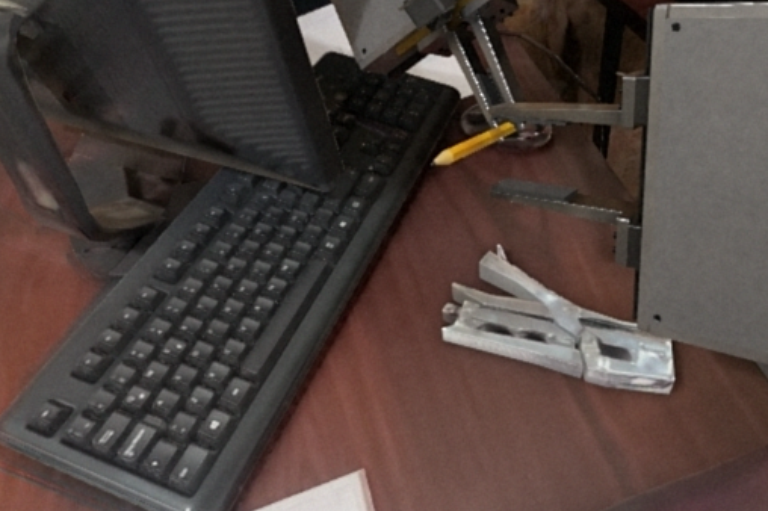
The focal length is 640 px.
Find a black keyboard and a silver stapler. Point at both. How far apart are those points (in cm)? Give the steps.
Black keyboard: pixel (195, 333), depth ≈ 45.6 cm
Silver stapler: pixel (602, 342), depth ≈ 45.5 cm
Difference in the image plane ≈ 29.2 cm
Depth difference = 45.6 - 45.5 = 0.1 cm
Distance = √(difference in the image plane² + depth difference²) = √(29.2² + 0.1²) = 29.2 cm
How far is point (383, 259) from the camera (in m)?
0.542
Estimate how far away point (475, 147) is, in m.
0.358
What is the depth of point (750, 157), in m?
0.281
